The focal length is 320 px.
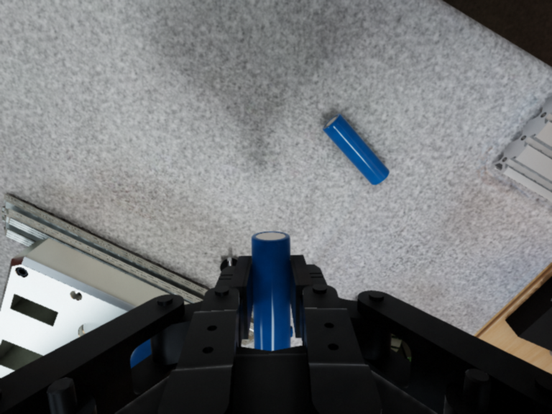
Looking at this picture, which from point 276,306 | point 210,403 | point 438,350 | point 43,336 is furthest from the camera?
point 43,336

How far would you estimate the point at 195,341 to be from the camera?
7.8cm

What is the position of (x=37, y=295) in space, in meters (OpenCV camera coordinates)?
(-0.203, 0.075, 0.274)

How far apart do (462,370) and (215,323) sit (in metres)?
0.062

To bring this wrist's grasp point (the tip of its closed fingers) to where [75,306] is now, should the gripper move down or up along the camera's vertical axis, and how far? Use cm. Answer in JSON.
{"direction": "down", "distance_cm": 5.1}

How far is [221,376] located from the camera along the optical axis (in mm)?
62

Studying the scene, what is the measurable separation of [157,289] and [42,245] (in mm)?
104

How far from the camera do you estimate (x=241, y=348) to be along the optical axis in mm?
86

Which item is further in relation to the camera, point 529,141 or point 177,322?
point 529,141

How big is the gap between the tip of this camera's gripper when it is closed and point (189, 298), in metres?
0.193

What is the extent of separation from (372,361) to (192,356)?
0.063 meters

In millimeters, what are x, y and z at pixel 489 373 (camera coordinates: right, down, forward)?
(48, 37, 73)

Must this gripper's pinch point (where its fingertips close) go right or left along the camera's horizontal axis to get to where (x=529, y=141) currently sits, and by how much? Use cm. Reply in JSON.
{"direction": "right", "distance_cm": 19.9}

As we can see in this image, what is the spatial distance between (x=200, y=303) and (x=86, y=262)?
0.224 meters

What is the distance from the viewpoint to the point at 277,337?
0.150 metres

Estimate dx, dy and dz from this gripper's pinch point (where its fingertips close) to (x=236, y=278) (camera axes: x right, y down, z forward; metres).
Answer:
(-0.013, -0.006, -0.024)

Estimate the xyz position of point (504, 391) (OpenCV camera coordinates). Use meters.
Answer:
(0.050, 0.040, 0.070)

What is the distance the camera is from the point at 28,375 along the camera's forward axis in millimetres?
74

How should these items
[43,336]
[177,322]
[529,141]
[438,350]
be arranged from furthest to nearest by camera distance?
[43,336] → [529,141] → [177,322] → [438,350]

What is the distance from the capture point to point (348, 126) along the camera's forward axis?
0.249 meters

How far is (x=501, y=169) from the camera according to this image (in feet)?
0.891

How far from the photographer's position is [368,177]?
0.264 m

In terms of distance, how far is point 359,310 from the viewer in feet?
0.352

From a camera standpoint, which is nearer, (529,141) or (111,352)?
(111,352)

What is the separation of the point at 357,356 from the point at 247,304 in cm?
6.1

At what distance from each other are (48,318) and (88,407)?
0.278 metres

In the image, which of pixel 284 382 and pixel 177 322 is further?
pixel 177 322
